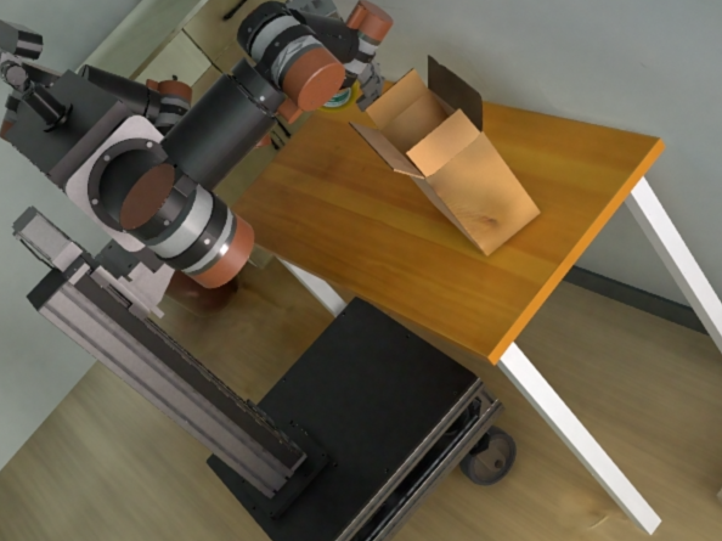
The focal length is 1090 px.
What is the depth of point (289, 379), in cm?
270.9
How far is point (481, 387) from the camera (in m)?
2.369
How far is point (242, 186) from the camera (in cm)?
365.1
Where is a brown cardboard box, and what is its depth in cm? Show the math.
Pixel: (445, 124)
Edges: (392, 85), (523, 226)
Apparent size = √((523 − 392)² + (226 − 85)²) = 192 px
True size ≈ 35.1 cm
Distance = focal length × true size ÷ apparent size = 1090 × 35.1 ÷ 192 = 199.3 cm
